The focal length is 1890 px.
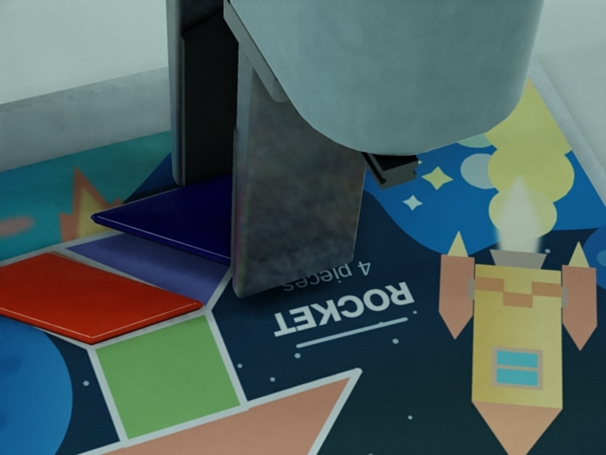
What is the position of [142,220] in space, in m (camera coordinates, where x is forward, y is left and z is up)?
(0.452, 0.038, 0.002)

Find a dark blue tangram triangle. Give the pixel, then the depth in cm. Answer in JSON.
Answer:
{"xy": [200, 204], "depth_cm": 45.6}

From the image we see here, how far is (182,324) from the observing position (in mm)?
452

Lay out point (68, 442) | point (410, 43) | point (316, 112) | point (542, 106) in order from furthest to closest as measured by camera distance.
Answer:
point (542, 106), point (68, 442), point (316, 112), point (410, 43)

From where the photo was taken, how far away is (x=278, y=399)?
1.441 ft

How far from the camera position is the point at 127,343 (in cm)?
44.8

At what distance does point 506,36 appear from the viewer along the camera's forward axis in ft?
1.044

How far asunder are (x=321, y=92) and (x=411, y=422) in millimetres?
131

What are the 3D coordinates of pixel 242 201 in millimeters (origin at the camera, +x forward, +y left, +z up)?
(415, 13, 6)

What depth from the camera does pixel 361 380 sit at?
1.456 ft

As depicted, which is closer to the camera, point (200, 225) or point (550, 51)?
point (200, 225)

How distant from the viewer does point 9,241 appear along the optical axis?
0.466 meters

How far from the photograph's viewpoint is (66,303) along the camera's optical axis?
0.451m

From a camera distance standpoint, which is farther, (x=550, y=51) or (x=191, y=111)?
(x=550, y=51)

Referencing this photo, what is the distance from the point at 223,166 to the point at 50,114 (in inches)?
2.09

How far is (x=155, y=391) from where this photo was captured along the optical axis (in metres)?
0.439

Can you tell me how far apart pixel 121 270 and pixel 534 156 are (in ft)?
0.374

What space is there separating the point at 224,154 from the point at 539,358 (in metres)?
0.090
